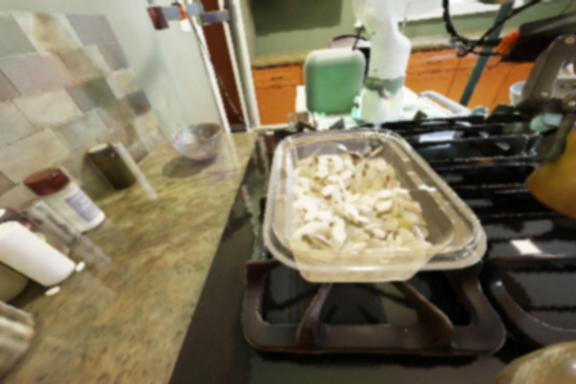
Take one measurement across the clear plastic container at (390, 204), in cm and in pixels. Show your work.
True size ≈ 14.1 cm
Opposite edges: (265, 204), (465, 204)
Size in pixels = 465 − 265 = 200 px
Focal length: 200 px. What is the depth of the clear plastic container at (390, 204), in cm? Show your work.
Depth = focal length × true size / size in pixels = 200 × 14.1 / 200 = 14.1 cm
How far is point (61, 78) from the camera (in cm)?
36.7
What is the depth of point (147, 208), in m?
0.38
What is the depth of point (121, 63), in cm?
49.1
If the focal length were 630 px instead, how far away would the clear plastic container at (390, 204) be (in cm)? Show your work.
Depth = focal length × true size / size in pixels = 630 × 14.1 / 200 = 44.4 cm
